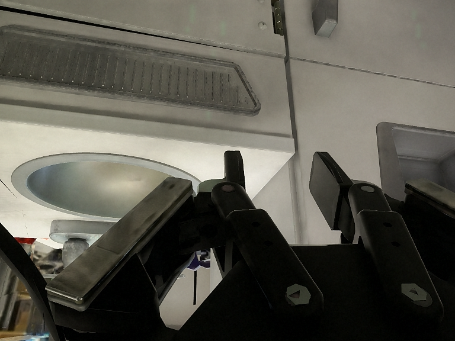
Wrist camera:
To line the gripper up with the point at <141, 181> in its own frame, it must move 101 mm down.
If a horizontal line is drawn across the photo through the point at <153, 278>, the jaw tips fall above it.
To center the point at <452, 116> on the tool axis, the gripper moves 179 mm right and 16 mm down.
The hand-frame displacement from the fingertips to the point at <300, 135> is 33 mm right, 14 mm down and 83 mm forward.
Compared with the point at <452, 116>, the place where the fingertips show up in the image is lower.
